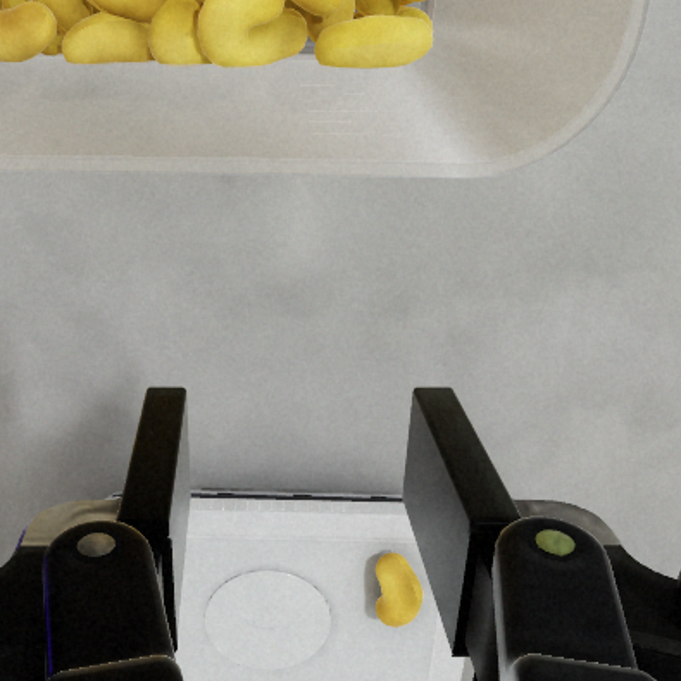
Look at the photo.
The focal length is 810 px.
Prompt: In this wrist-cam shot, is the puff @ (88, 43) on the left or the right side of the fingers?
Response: Left.

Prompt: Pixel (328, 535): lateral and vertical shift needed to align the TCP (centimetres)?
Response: Right: 2cm, down: 12cm.

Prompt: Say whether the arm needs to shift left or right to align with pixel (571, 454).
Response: Right.

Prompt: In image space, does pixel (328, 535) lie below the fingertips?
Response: Yes.

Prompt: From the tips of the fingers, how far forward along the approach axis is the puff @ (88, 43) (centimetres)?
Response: 13cm.

